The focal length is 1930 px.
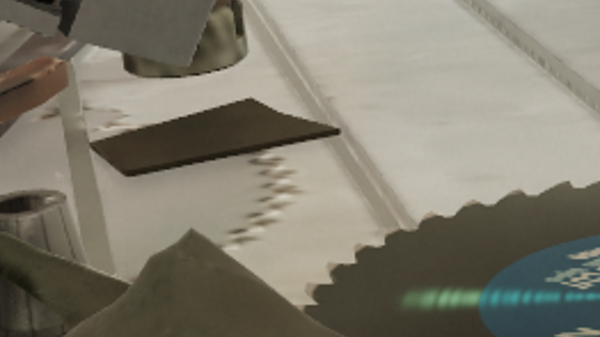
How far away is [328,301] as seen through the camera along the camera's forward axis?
508 millimetres

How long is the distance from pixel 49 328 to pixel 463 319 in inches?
4.21

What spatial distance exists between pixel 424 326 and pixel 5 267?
0.347 ft

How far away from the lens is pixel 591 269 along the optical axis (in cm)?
50.9

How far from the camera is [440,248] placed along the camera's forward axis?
0.536 metres

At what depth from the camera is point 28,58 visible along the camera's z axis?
80.2 cm

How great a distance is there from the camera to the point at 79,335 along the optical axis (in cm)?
37.5

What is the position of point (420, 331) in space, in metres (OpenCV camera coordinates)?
(0.030, 0.040, 0.482)

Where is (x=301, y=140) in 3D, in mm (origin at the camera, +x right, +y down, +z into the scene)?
(0, -9, 661)

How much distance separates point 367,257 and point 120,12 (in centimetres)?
12.9

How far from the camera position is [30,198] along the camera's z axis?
511mm

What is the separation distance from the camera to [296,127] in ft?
2.202

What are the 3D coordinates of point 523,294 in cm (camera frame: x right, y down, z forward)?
(5.7, 3.2, 49.8)

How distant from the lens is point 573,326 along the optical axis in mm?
475

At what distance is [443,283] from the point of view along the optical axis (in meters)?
0.511
